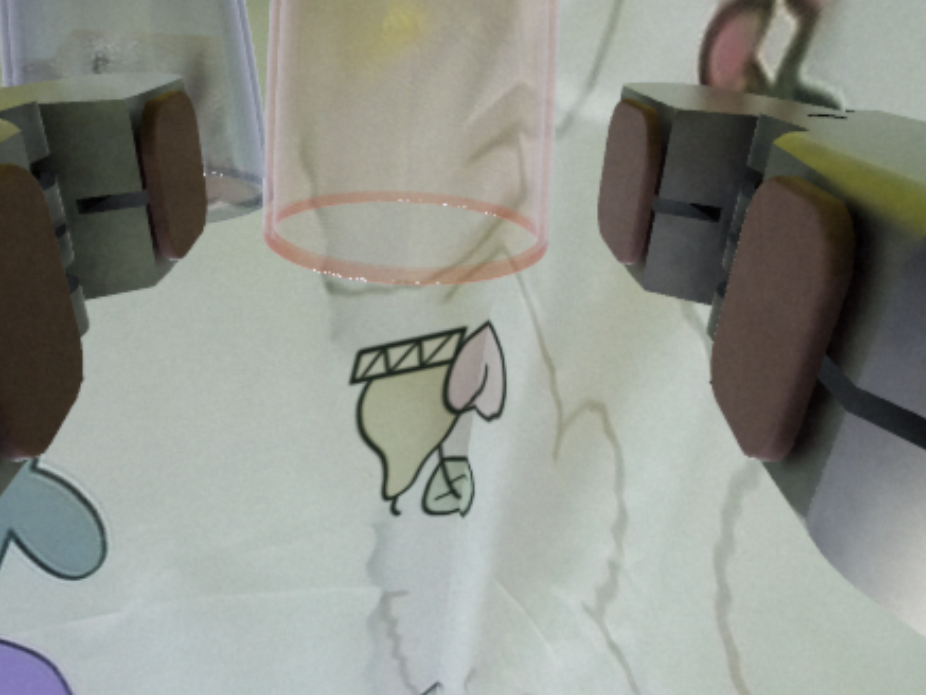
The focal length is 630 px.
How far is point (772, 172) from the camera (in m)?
0.075
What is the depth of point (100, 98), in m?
0.102
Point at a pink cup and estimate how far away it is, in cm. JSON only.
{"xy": [357, 70], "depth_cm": 13.6}
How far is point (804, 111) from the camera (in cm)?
9.4
